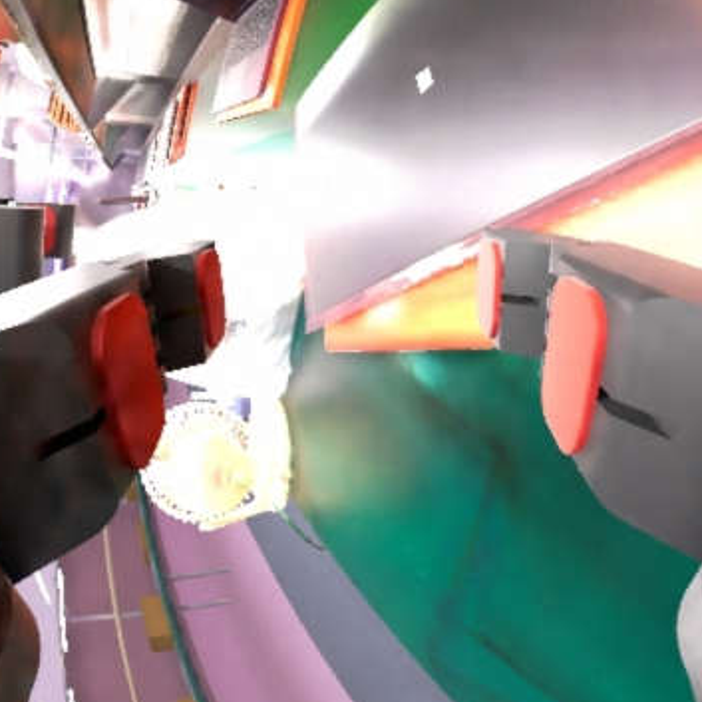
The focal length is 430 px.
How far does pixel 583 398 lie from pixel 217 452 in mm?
386

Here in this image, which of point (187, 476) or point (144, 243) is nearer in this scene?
point (144, 243)

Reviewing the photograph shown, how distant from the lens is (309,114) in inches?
13.54

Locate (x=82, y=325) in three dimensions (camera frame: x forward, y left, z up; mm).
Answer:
(62, 45, 4)

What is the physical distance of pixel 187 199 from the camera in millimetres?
362

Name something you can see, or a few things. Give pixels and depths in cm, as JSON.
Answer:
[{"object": "closed grey laptop", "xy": [466, 58], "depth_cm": 18.3}]

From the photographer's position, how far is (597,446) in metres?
0.07

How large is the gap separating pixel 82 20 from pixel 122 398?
1660 mm

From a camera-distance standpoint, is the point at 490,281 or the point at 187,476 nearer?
the point at 490,281

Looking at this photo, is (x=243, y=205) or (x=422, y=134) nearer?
(x=422, y=134)

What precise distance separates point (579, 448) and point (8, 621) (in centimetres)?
9.8

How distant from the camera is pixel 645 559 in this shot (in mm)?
143

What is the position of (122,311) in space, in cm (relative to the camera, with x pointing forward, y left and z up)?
(7.4, 4.4, 0.7)

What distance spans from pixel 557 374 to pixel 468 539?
0.633 ft

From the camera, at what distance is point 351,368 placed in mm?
351

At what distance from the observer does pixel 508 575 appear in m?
0.21

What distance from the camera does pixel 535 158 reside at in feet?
0.52

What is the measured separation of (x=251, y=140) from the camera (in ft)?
1.97
